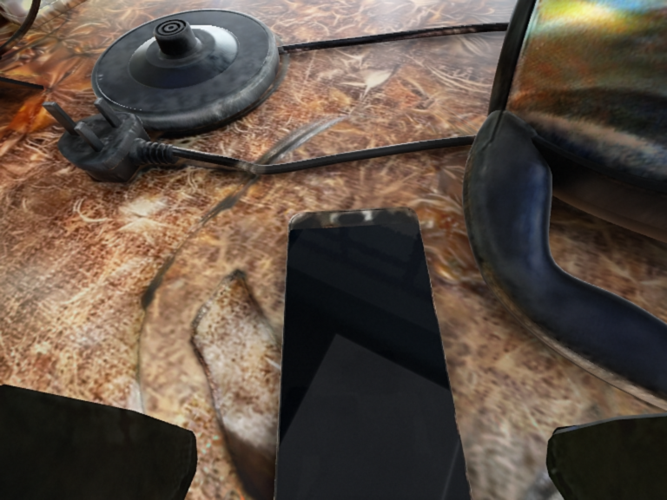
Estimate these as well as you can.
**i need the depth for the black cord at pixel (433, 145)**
0.196 meters

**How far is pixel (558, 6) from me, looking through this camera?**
0.109 meters

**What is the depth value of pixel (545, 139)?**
0.127 meters

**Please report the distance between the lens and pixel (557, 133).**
0.122 meters

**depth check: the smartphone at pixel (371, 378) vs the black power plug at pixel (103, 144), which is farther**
The black power plug

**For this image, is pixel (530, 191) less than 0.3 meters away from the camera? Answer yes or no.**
Yes

